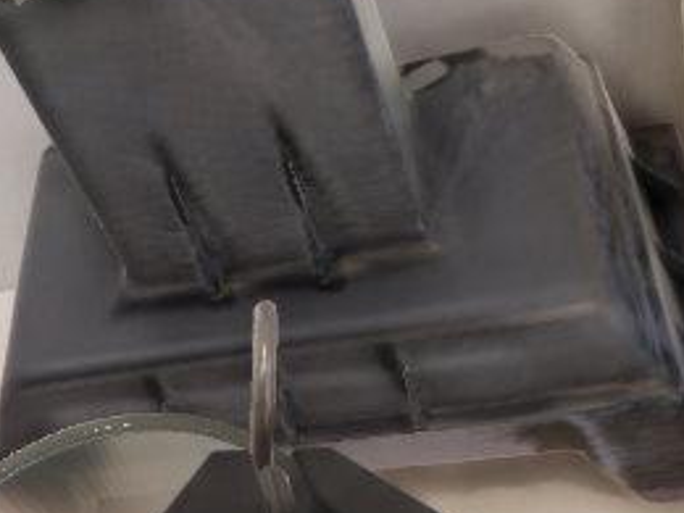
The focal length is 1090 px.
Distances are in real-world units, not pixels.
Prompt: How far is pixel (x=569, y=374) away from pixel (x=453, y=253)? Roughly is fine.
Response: Between pixel (x=569, y=374) and pixel (x=453, y=253), the distance is 0.03 m.

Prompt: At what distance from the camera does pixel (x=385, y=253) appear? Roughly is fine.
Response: The depth of pixel (x=385, y=253) is 0.22 m.

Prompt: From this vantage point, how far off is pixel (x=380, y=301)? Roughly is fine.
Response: In camera coordinates, pixel (x=380, y=301) has a depth of 0.22 m.

